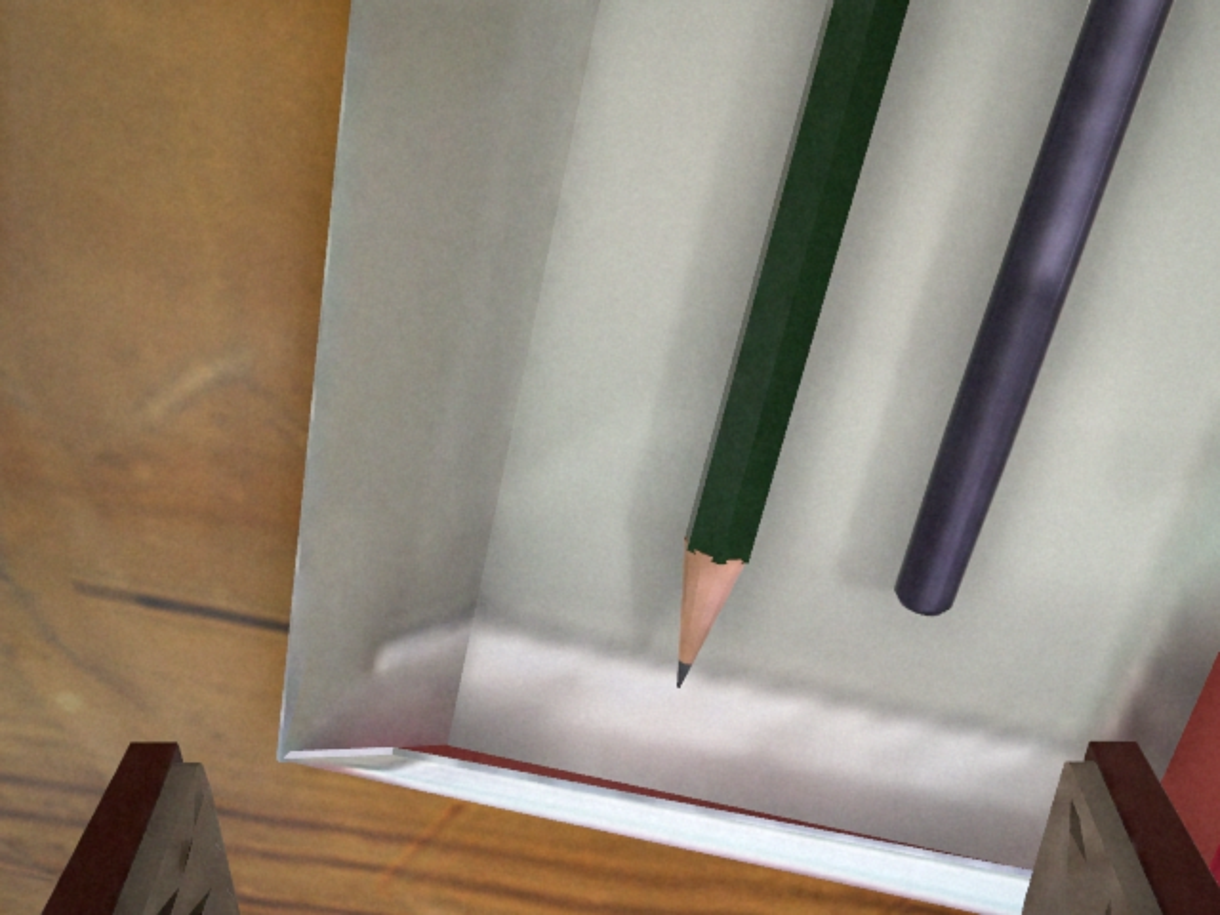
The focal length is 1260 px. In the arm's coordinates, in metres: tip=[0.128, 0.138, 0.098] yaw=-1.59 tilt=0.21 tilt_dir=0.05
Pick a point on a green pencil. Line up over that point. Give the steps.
Green pencil: at (813, 168)
Where the gripper would land: (632, 589)
Gap right in the image ≈ 0.016 m
Gap up in the image ≈ 0.048 m
Image right, in the arm's axes = (cos(yaw), sin(yaw)) = (cos(-1.59), sin(-1.59)) = (-0.019, -1.000)
Image up, in the arm's axes = (-sin(yaw), cos(yaw)) = (1.000, -0.019)
Move = gap right × image right + gap up × image up = 0.016 × (-0.019, -1.000) + 0.048 × (1.000, -0.019) = (0.048, -0.017) m
Target = tip + move = (0.128, 0.138) + (0.048, -0.017) = (0.176, 0.121) m
Length of the move = √(0.048² + (-0.017)²) = 0.051 m
Lined up to begin with (within 0.02 m)? 0.051 ≥ 0.02, so no
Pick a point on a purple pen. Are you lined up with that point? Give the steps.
Purple pen: at (1100, 81)
Where the gripper would land: (632, 589)
Gap right in the image ≈ 0.043 m
Gap up in the image ≈ 0.057 m
Image right, in the arm's axes = (cos(yaw), sin(yaw)) = (cos(-1.59), sin(-1.59)) = (-0.019, -1.000)
Image up, in the arm's axes = (-sin(yaw), cos(yaw)) = (1.000, -0.019)
Move = gap right × image right + gap up × image up = 0.043 × (-0.019, -1.000) + 0.057 × (1.000, -0.019) = (0.056, -0.044) m
Target = tip + move = (0.128, 0.138) + (0.056, -0.044) = (0.184, 0.094) m
Length of the move = √(0.056² + (-0.044)²) = 0.071 m
Lined up (within 0.02 m)? 0.071 ≥ 0.02, so no
